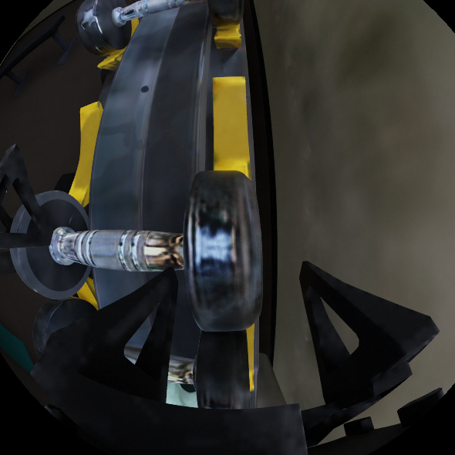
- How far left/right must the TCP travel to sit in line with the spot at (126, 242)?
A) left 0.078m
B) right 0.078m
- A
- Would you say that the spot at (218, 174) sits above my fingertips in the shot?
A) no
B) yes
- B
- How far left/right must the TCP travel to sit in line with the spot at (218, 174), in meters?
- Left 0.010m.
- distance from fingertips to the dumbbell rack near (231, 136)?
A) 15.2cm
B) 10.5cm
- A
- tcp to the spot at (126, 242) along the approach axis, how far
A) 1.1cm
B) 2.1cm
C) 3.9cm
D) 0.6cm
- B
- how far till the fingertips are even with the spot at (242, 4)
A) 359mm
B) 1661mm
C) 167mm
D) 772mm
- C
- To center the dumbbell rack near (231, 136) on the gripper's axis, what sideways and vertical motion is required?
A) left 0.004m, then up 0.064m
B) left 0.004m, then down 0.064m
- A
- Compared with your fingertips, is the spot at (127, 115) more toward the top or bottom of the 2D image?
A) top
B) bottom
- A
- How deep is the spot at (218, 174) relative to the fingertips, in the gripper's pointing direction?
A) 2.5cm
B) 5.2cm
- A
